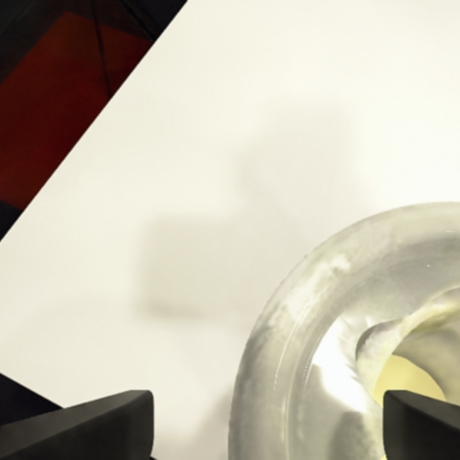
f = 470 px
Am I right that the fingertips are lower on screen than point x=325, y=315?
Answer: yes
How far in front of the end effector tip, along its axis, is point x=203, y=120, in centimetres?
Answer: ~29.6 cm
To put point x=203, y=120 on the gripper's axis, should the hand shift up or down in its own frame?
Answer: up
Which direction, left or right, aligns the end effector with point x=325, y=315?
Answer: right
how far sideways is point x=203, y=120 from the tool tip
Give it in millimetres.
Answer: 59 mm left
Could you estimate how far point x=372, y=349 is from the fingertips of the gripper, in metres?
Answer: ~0.045 m
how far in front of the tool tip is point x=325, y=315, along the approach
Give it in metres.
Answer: ~0.025 m
